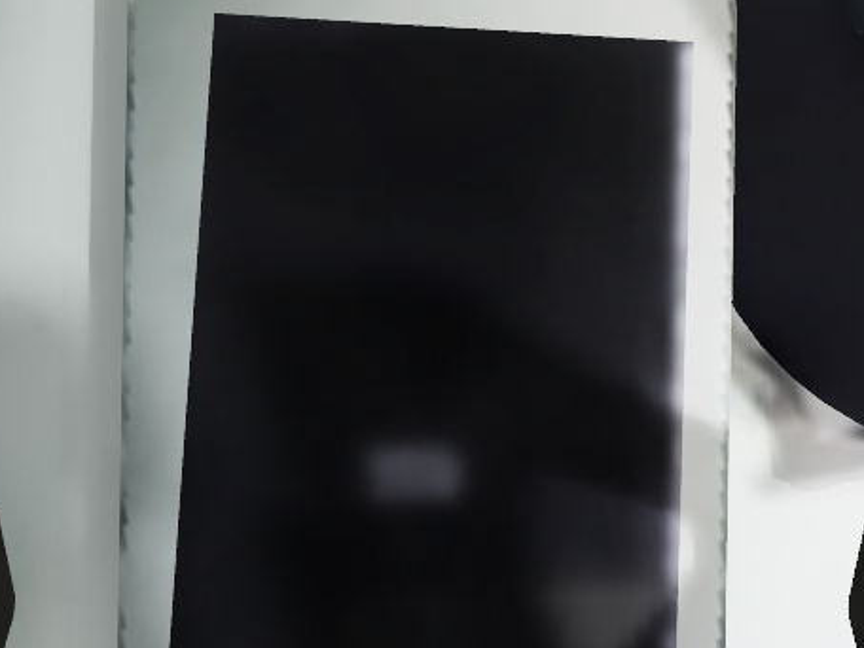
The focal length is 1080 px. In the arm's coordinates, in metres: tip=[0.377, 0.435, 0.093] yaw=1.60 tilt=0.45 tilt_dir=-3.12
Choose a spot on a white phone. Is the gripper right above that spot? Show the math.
White phone: pixel (324, 421)
Spot straight below the gripper: (434, 536)
Offset right in the image ≈ -0.013 m
Offset up in the image ≈ 0.012 m
Image right, in the arm's axes = (cos(yaw), sin(yaw)) = (cos(1.60), sin(1.60)) = (-0.029, 1.000)
Image up, in the arm's axes = (-sin(yaw), cos(yaw)) = (-1.000, -0.029)
Move = offset right × image right + offset up × image up = -0.013 × (-0.029, 1.000) + 0.012 × (-1.000, -0.029) = (-0.012, -0.013) m
New position = tip + move = (0.377, 0.435) + (-0.012, -0.013) = (0.365, 0.422) m
Distance to move = √((-0.012)² + (-0.013)²) = 0.018 m
Lined up (within 0.02 m)? 0.018 < 0.02, so yes
